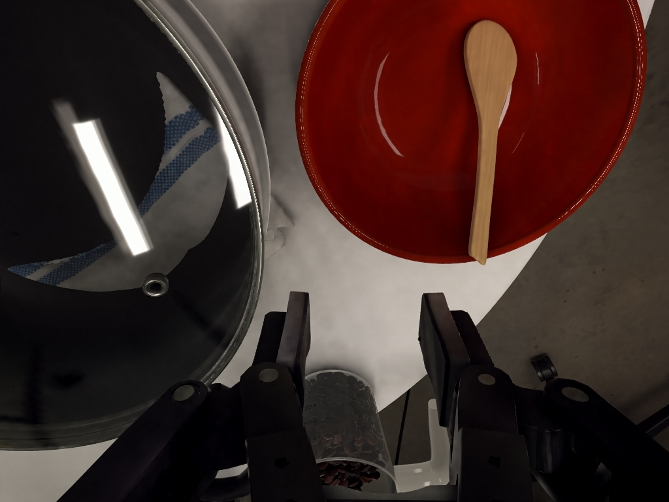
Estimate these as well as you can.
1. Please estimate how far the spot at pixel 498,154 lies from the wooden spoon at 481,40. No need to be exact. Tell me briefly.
Around 0.07 m, point to point.
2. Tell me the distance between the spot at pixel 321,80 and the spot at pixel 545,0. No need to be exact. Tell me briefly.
Straight line: 0.11 m.
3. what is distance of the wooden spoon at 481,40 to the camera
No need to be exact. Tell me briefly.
I'd say 0.25 m.
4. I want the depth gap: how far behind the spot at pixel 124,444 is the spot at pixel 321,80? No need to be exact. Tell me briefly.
I'd say 0.14 m.
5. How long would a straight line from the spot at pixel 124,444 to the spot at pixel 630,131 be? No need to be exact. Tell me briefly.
Approximately 0.25 m.
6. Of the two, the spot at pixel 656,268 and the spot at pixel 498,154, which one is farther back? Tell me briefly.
the spot at pixel 656,268
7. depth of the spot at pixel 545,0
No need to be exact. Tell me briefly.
Estimated at 0.24 m.
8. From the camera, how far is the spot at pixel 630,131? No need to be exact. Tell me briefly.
Depth: 0.24 m.
